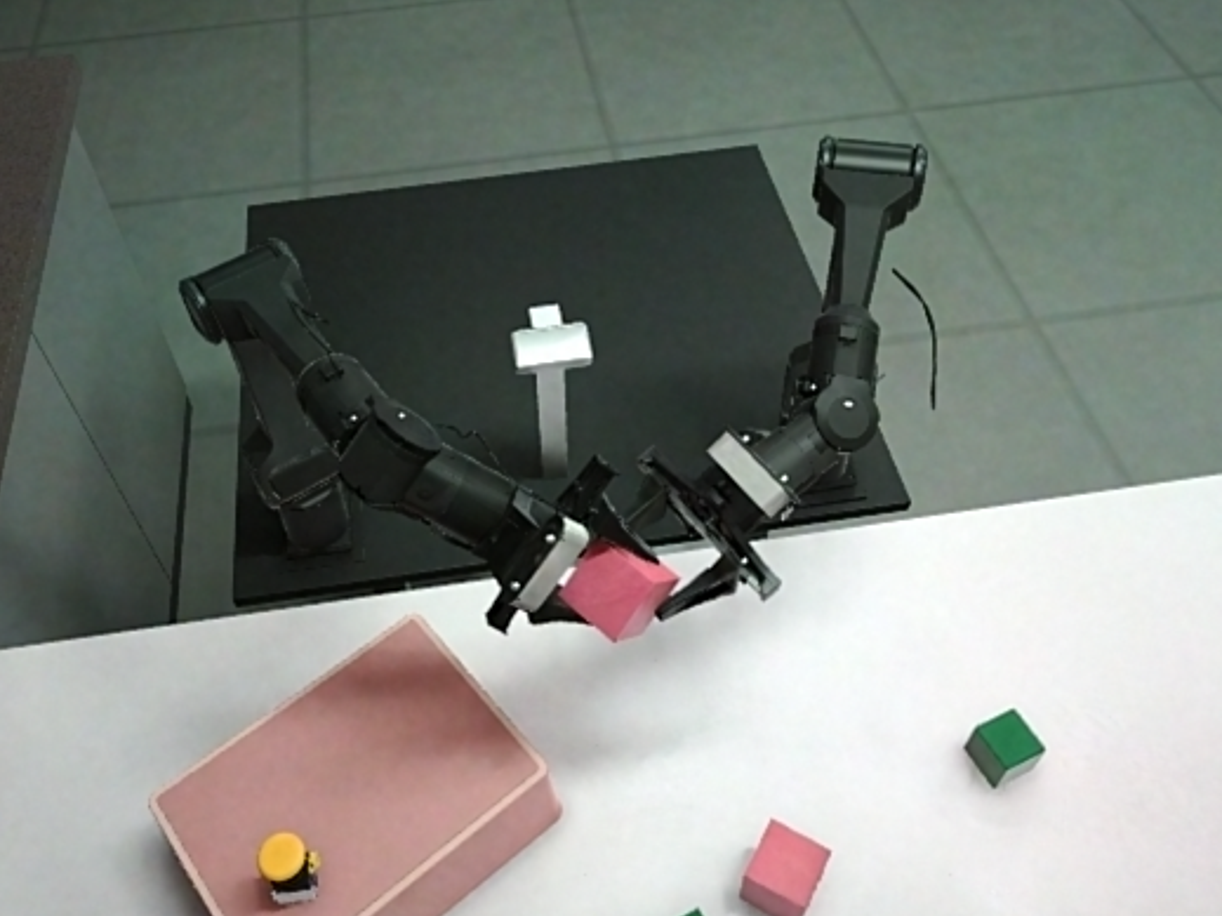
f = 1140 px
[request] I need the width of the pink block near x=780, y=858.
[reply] 5.8 cm
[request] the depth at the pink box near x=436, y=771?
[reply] 103.3 cm
